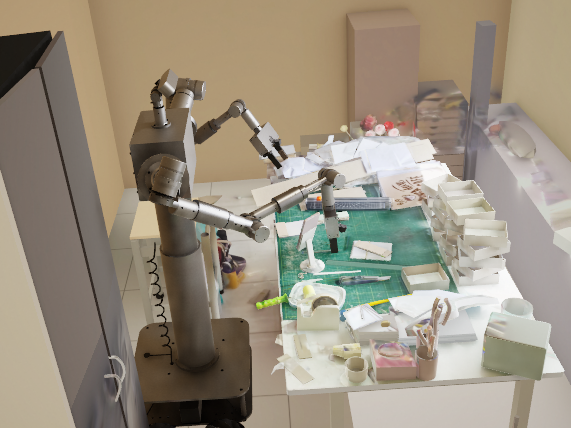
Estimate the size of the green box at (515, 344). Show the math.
True size ≈ 16.6 cm
Endpoints: (509, 373), (521, 317)
Size in the image = √((521 - 509)² + (373 - 317)²) = 57 px
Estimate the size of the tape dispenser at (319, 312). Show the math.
True size ≈ 13.1 cm
Endpoints: (297, 312), (338, 312)
Size in the image = 338 - 297 = 41 px
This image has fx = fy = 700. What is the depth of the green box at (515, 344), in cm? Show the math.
Depth = focal length × true size / size in the image = 700 × 16.6 / 57 = 203.9 cm
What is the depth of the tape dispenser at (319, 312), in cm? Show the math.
Depth = focal length × true size / size in the image = 700 × 13.1 / 41 = 223.7 cm
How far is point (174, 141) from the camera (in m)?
2.27
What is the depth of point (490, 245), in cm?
227.1
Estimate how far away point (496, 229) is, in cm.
234.8
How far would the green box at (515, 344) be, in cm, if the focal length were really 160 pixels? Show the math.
Depth = focal length × true size / size in the image = 160 × 16.6 / 57 = 46.6 cm
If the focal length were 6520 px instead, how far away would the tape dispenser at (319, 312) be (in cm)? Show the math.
Depth = focal length × true size / size in the image = 6520 × 13.1 / 41 = 2083.2 cm
